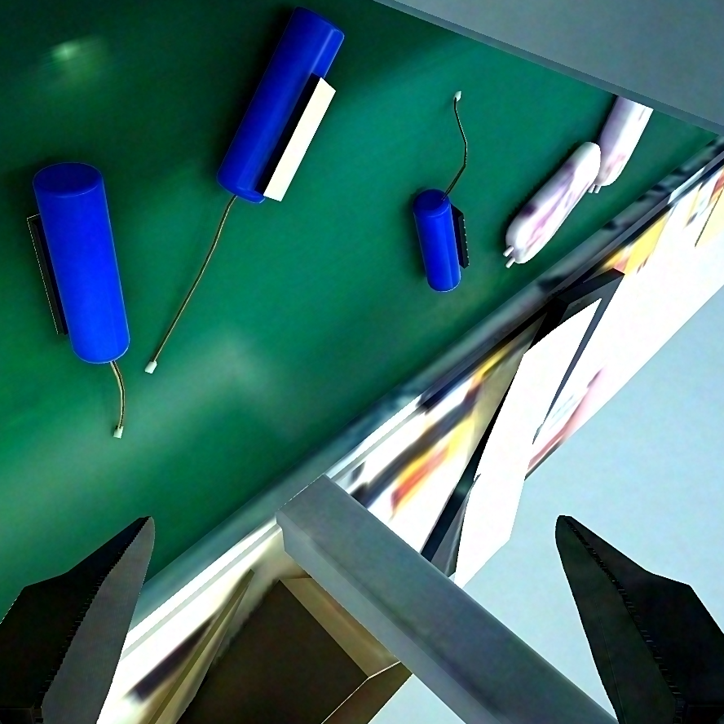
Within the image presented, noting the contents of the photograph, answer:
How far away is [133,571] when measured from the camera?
0.142 metres

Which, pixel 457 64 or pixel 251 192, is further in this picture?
pixel 457 64

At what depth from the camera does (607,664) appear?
0.423 ft

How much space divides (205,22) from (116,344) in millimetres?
110

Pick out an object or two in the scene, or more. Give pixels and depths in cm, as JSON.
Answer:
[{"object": "rounded capsule", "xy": [543, 211], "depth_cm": 46.8}]

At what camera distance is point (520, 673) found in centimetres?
35.4

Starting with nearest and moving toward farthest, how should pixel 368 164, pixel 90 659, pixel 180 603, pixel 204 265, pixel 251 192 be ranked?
pixel 90 659 < pixel 251 192 < pixel 204 265 < pixel 368 164 < pixel 180 603

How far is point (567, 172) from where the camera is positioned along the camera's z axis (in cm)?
47.7

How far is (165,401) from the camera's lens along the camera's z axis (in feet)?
1.045

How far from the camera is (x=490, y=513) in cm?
68.8

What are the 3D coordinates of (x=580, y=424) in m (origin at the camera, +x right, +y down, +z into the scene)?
(0.253, 0.072, 0.846)

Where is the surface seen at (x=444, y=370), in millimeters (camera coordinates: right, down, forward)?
(56, 6, 493)

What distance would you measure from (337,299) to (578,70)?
24.5cm

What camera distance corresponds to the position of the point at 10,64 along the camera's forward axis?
19.8cm

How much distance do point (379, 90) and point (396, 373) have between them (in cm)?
20.0

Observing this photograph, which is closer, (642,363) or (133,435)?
(133,435)

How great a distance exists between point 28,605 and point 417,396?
369mm

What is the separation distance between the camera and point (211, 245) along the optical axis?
29.0 cm
